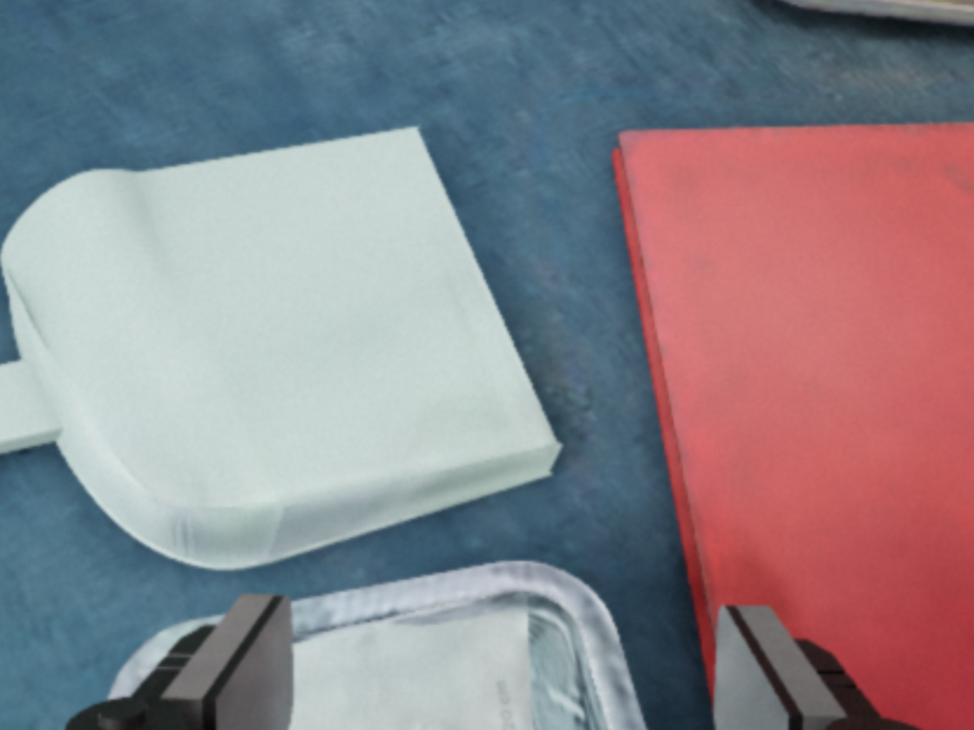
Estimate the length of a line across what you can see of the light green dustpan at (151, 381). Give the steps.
Physical span ≈ 12.3 cm
Endpoints: (86, 171), (209, 567)
Apparent span = √((209 - 86)² + (567 - 171)²) = 415 px
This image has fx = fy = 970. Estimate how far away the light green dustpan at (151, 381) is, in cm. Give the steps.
Distance from the camera = focal length × physical span / apparent span = 970 × 12.3 / 415 = 28.7 cm
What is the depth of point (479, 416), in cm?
28.6
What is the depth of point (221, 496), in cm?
26.2
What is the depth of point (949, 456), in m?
0.293
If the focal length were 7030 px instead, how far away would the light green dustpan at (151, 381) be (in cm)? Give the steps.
Distance from the camera = focal length × physical span / apparent span = 7030 × 12.3 / 415 = 208.4 cm
